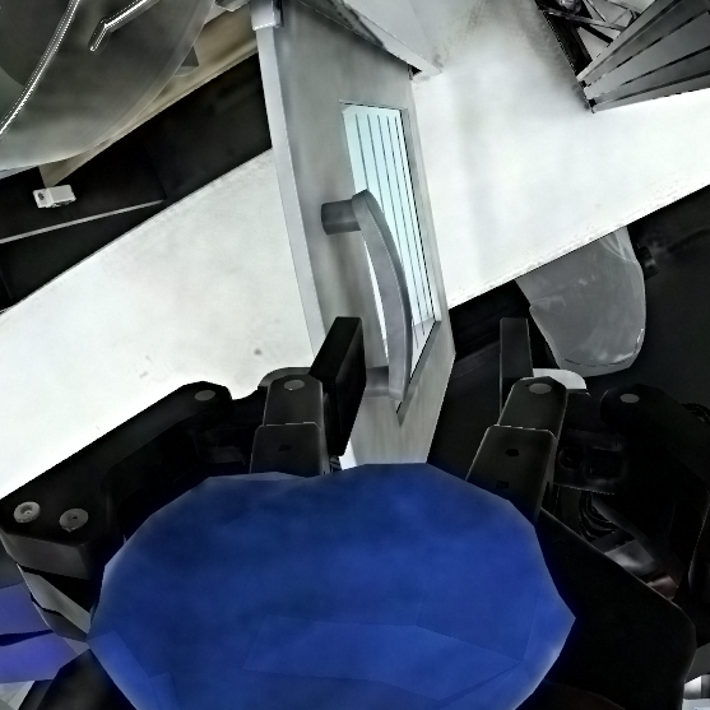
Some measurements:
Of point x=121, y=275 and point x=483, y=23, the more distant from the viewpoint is point x=121, y=275.
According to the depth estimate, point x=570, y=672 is 6.7 cm from the camera.
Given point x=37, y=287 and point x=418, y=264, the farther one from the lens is point x=37, y=287.
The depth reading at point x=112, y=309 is 80.0 cm.
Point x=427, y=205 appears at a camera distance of 54.3 cm.
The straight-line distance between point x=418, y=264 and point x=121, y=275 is 44.6 cm.
